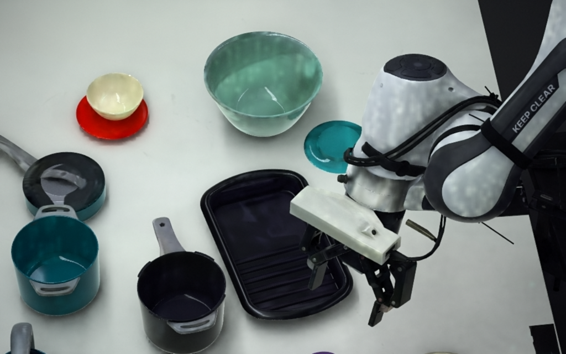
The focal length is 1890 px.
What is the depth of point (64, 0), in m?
2.880
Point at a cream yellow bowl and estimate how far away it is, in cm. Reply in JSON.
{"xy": [125, 93], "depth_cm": 273.4}
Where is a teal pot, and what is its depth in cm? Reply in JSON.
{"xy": [70, 274], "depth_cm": 253.3}
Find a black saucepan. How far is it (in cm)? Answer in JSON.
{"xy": [165, 282], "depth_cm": 248.9}
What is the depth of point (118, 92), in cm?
273.6
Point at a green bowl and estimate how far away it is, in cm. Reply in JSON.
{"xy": [256, 73], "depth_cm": 274.3}
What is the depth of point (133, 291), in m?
2.518
